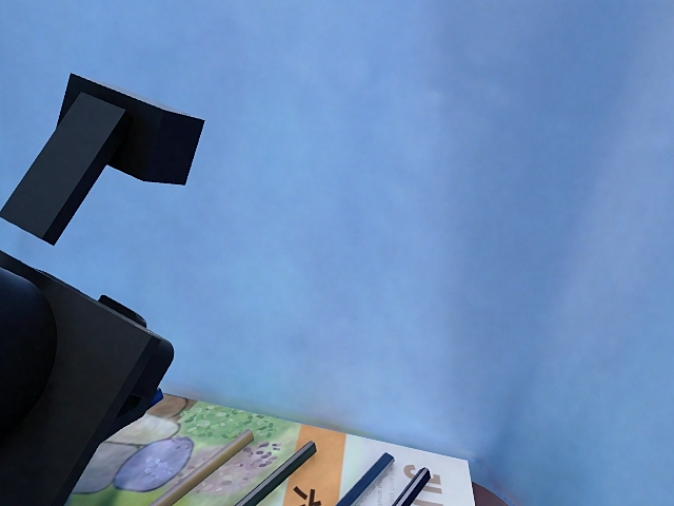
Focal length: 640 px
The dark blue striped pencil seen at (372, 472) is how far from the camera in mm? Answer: 332
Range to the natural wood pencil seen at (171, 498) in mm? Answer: 294
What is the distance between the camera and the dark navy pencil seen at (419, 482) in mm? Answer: 334
